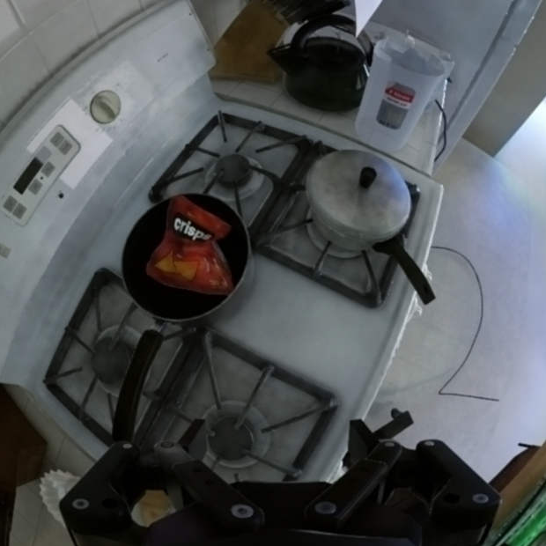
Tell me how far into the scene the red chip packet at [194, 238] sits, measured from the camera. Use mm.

approximately 370mm

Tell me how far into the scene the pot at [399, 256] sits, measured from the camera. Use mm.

approximately 360mm

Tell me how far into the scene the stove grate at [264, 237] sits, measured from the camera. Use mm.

approximately 431mm

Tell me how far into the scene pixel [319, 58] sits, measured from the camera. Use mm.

approximately 461mm

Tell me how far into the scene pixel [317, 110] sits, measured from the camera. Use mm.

approximately 540mm

